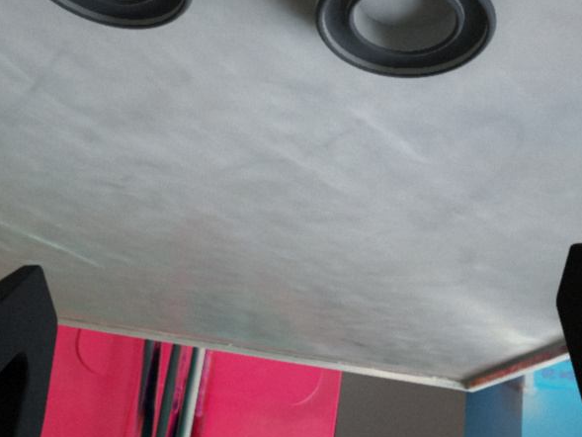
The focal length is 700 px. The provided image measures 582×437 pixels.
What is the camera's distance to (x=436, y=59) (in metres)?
0.313

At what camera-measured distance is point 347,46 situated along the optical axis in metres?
0.313

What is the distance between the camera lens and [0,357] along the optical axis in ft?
0.326

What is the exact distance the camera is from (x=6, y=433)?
104 mm

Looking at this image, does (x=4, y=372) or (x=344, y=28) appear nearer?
(x=4, y=372)

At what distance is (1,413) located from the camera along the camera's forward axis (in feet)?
0.348

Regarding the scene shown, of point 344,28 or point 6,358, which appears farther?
point 344,28

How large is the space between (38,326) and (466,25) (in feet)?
0.755

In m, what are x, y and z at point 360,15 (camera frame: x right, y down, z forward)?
(0.030, -0.088, 0.302)

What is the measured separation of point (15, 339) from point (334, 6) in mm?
222

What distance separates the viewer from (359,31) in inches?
11.82

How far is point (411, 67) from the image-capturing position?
318mm

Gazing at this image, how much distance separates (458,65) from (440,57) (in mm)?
11

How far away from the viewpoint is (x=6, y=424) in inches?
4.14

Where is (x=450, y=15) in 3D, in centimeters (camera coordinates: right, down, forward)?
(6.8, -8.7, 29.8)

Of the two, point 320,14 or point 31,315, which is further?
point 320,14

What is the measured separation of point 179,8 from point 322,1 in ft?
0.207
